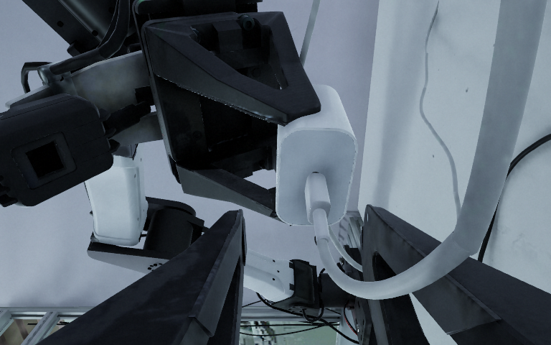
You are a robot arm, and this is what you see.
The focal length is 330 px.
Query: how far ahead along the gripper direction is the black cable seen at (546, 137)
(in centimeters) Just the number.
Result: 11.0
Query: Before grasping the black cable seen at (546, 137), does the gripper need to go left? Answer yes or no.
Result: No
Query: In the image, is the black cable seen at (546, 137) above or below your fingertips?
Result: Above
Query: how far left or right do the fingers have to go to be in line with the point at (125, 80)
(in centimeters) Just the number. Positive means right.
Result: -8.8
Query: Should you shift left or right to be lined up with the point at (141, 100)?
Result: left
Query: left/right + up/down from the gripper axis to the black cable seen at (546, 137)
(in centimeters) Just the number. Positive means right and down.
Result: 16.1, 1.9
